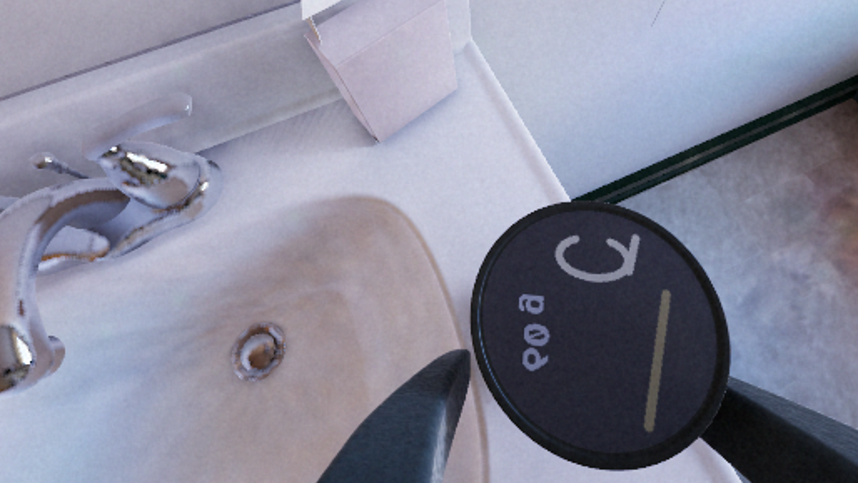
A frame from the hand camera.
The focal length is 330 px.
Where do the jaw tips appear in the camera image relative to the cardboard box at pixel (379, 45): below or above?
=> below
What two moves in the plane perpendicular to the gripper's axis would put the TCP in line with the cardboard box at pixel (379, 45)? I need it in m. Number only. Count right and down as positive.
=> -0.097, -0.174
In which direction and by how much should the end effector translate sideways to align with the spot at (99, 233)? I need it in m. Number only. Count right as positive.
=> -0.307
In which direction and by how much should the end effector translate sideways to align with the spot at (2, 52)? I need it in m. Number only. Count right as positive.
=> -0.323
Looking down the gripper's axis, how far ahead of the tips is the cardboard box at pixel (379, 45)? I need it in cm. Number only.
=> 3.6
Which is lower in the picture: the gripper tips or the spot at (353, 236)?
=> the gripper tips
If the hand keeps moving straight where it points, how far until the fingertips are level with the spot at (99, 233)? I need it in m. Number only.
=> 0.071
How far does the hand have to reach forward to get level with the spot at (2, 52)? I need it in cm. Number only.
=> 2.4
